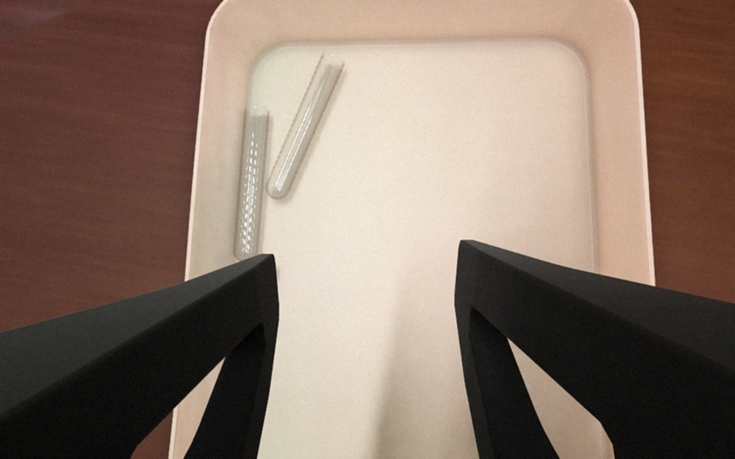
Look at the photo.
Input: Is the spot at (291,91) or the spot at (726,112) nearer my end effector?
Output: spot at (291,91)
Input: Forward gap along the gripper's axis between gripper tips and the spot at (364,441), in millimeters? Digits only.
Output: 77
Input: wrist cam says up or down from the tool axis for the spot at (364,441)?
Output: down
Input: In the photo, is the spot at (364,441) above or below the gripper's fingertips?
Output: below
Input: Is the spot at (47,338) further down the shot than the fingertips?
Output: yes
